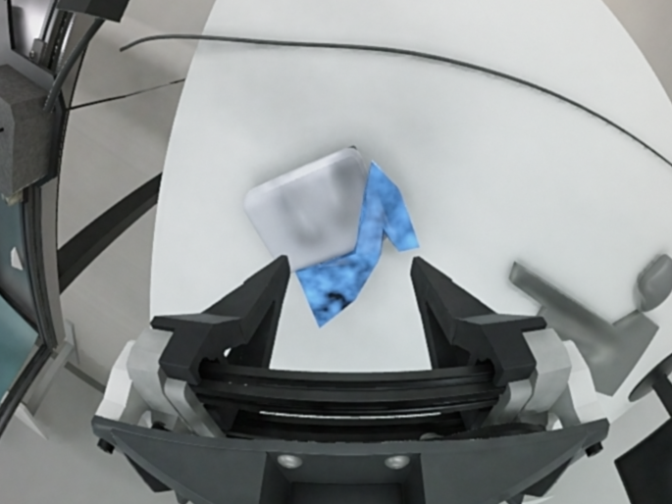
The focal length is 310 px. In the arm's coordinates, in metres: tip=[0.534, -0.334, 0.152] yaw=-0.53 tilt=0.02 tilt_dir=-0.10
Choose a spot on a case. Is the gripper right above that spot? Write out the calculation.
Case: at (342, 227)
Spot straight below the gripper: (350, 217)
Gap right in the picture ≈ -0.005 m
Gap up in the picture ≈ -0.007 m
Picture right, in the arm's axes = (cos(yaw), sin(yaw)) = (cos(-0.53), sin(-0.53)) = (0.863, -0.506)
Picture up, in the arm's axes = (-sin(yaw), cos(yaw)) = (0.506, 0.863)
Move = gap right · picture right + gap up · picture up = -0.005 · (0.863, -0.506) + (-0.007) · (0.506, 0.863) = (-0.008, -0.004) m
New position = tip + move = (0.534, -0.334) + (-0.008, -0.004) = (0.526, -0.338) m
Distance to move = √((-0.008)² + (-0.004)²) = 0.009 m
Lined up (within 0.02 m)? 0.009 < 0.02, so yes
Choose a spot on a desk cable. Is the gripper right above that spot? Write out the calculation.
Desk cable: at (556, 94)
Spot straight below the gripper: (350, 217)
Gap right in the picture ≈ 0.165 m
Gap up in the picture ≈ 0.096 m
Picture right, in the arm's axes = (cos(yaw), sin(yaw)) = (cos(-0.53), sin(-0.53)) = (0.863, -0.506)
Picture up, in the arm's axes = (-sin(yaw), cos(yaw)) = (0.506, 0.863)
Move = gap right · picture right + gap up · picture up = 0.165 · (0.863, -0.506) + 0.096 · (0.506, 0.863) = (0.191, -0.001) m
New position = tip + move = (0.534, -0.334) + (0.191, -0.001) = (0.725, -0.335) m
Distance to move = √(0.191² + (-0.001)²) = 0.191 m
Lined up (within 0.02 m)? 0.191 ≥ 0.02, so no
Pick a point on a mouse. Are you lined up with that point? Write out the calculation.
Mouse: at (662, 272)
Spot straight below the gripper: (350, 217)
Gap right in the picture ≈ 0.409 m
Gap up in the picture ≈ -0.079 m
Picture right, in the arm's axes = (cos(yaw), sin(yaw)) = (cos(-0.53), sin(-0.53)) = (0.863, -0.506)
Picture up, in the arm's axes = (-sin(yaw), cos(yaw)) = (0.506, 0.863)
Move = gap right · picture right + gap up · picture up = 0.409 · (0.863, -0.506) + (-0.079) · (0.506, 0.863) = (0.313, -0.275) m
New position = tip + move = (0.534, -0.334) + (0.313, -0.275) = (0.847, -0.609) m
Distance to move = √(0.313² + (-0.275)²) = 0.417 m
Lined up (within 0.02 m)? 0.417 ≥ 0.02, so no
